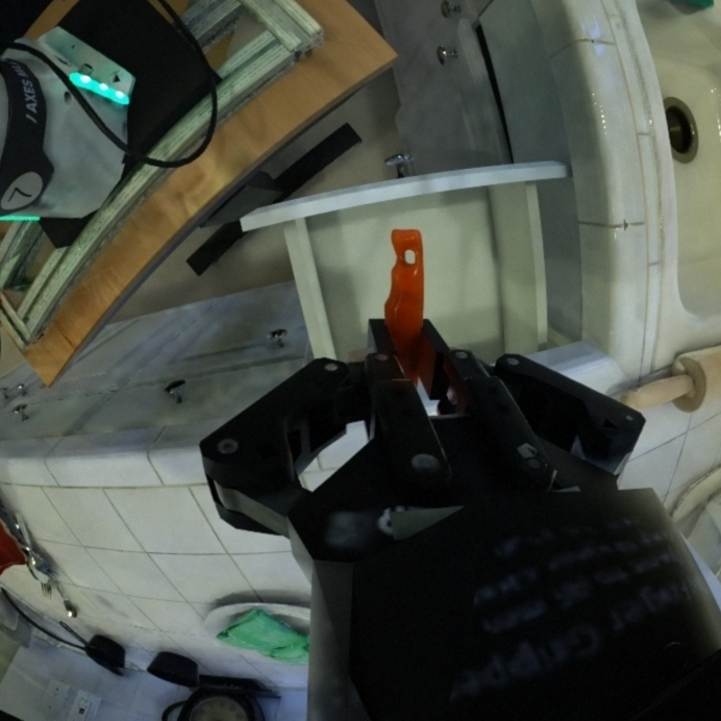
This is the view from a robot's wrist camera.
Operator: Sideways distance, fingertips to the wooden rolling pin (centimetres)? Digits only. Count right as positive.
Robot: +30.9
Operator: wrist camera vertical offset from the gripper's centerline to the wooden rolling pin
(Unit: centimetres) Digits only. Use signs: + is up.
Robot: -6.2
Operator: Estimate how much forward motion is left before the fingertips draw even with the wooden rolling pin. (Unit: centimetres) Digits only.
Robot: 3.5
